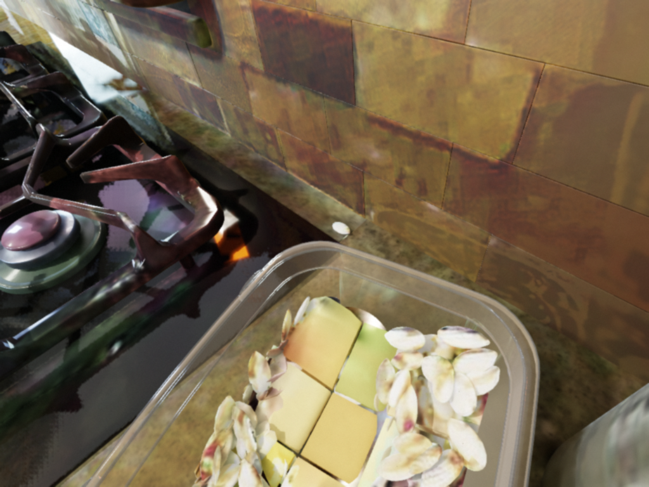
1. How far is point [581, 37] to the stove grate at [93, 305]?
27.9 centimeters
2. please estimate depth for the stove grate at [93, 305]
22.7 centimeters
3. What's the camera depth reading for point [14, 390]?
22.3 centimeters
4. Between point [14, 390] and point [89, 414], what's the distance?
5.7 centimeters
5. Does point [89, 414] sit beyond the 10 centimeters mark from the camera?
Yes
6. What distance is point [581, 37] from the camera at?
13.2 centimeters
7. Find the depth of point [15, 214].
34.1 centimeters
